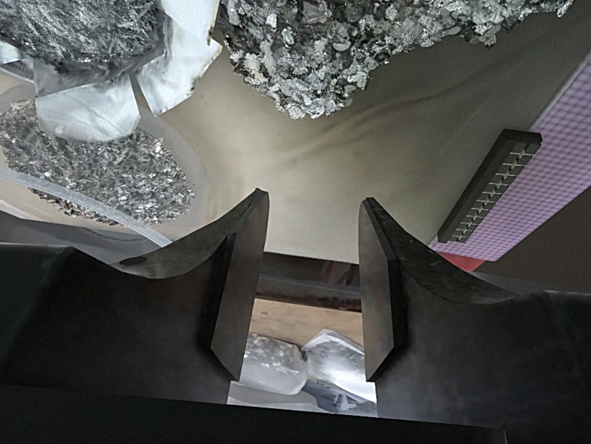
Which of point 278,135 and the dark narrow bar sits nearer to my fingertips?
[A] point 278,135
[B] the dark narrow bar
A

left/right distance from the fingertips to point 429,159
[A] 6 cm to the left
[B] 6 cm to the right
B

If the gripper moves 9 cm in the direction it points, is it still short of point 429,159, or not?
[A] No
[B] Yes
A

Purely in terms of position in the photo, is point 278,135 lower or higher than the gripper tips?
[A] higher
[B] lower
A

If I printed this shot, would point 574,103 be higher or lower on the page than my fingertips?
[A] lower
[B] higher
B

